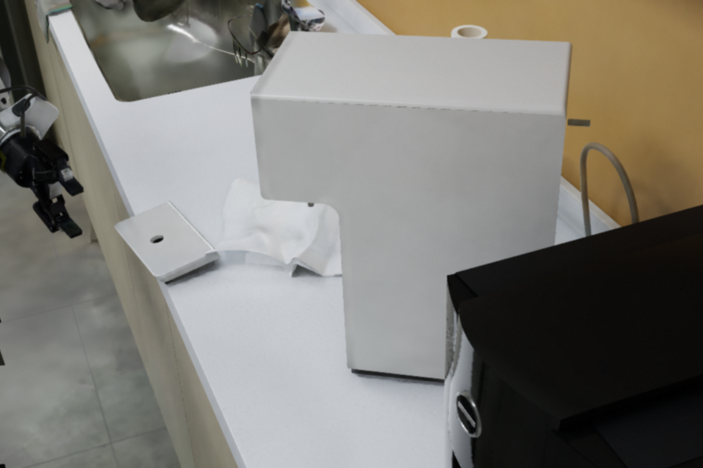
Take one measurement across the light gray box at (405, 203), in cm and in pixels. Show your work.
True size ≈ 40.6 cm
Edge pixels: (399, 377), (412, 35)
Size in pixels = √((412 - 399)² + (377 - 35)²) = 342 px
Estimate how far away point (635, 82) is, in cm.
135.2
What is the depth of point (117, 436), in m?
2.492
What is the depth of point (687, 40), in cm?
123.2
